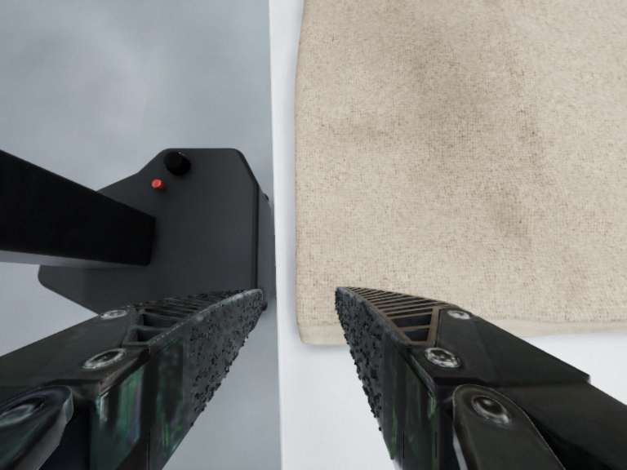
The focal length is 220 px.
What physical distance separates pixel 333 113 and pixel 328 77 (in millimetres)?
37

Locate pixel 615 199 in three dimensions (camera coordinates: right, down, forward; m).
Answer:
(0.206, -0.024, 0.148)

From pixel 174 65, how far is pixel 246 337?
160.6cm

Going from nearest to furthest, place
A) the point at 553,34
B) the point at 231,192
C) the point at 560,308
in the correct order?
1. the point at 560,308
2. the point at 553,34
3. the point at 231,192

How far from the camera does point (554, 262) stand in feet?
0.480

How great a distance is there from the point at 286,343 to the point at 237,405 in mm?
912

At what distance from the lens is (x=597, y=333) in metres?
0.140

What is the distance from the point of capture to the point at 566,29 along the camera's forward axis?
0.181m

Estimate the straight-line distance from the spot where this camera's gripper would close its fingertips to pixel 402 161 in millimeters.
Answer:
127

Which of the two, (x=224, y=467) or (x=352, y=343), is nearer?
(x=352, y=343)

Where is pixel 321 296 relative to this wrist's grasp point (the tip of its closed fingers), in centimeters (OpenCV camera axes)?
(1.2, 0.7, 3.1)

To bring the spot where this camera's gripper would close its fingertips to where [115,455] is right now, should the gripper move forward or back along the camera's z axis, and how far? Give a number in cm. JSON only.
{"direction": "back", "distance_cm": 7.7}

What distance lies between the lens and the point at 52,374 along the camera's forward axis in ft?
0.108

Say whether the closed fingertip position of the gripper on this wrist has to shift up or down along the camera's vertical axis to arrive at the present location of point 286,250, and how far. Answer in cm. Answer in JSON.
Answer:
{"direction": "up", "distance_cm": 2.2}

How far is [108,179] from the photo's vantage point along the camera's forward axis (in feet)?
3.313

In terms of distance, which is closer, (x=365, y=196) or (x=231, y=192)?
(x=365, y=196)

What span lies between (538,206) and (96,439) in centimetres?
22.1

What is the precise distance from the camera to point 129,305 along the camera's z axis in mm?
65

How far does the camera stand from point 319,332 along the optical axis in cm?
13.6

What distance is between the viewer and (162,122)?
3.554 ft

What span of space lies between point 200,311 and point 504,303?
0.177 metres

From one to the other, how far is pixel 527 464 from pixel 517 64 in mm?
251

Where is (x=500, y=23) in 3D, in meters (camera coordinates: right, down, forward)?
(0.155, -0.176, 0.180)

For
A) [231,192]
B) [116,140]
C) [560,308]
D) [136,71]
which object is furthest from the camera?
[136,71]

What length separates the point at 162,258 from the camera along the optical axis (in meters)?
0.616

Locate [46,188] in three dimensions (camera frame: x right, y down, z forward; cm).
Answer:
(-46.3, -8.1, 37.6)

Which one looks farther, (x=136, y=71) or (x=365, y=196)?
(x=136, y=71)
